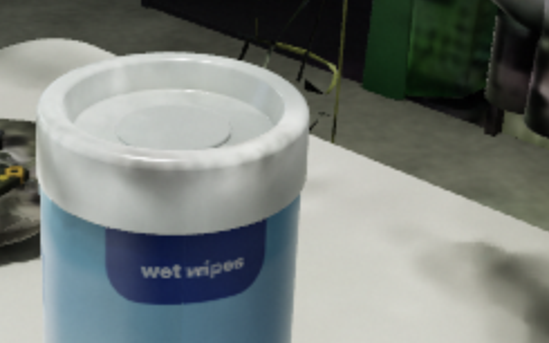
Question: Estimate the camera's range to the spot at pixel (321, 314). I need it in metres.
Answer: 0.726

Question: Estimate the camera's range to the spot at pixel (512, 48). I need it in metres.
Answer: 0.578

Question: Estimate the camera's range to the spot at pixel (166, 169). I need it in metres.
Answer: 0.430

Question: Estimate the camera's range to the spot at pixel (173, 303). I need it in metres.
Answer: 0.457

